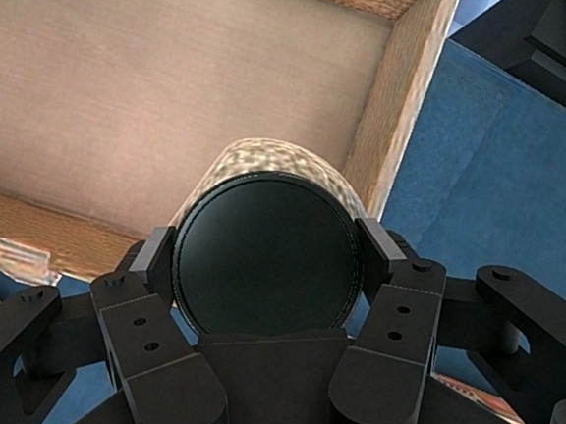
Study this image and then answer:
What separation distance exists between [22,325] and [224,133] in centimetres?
28.8

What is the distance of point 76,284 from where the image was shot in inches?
14.60

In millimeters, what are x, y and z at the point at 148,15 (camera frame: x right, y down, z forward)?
(-113, -165, 350)

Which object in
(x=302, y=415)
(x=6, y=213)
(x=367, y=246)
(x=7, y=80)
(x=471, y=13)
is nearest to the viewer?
(x=302, y=415)

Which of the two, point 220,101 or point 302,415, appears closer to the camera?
point 302,415

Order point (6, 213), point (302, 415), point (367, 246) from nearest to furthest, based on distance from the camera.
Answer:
point (302, 415) < point (367, 246) < point (6, 213)

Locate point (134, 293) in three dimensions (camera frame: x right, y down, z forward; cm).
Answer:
(-3.6, 2.0, 10.2)

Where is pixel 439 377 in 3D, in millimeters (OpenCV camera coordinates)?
(138, 147, 385)

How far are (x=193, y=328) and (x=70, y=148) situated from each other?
28.1 cm

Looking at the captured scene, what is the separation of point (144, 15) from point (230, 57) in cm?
7.9

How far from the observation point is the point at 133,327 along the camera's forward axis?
8.0 centimetres

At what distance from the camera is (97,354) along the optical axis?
0.11 meters

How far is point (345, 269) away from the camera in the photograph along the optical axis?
143 mm

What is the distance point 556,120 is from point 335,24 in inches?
8.30

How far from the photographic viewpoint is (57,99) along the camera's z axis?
13.87 inches

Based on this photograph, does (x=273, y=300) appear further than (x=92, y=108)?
No

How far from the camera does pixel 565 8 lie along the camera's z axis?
0.36m

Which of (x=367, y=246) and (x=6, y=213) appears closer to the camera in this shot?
(x=367, y=246)

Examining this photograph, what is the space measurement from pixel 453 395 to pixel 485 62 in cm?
37.1

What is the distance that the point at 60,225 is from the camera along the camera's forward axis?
1.078 feet

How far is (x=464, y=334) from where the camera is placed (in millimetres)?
109

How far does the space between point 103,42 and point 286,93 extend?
159 mm

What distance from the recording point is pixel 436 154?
1.239 ft
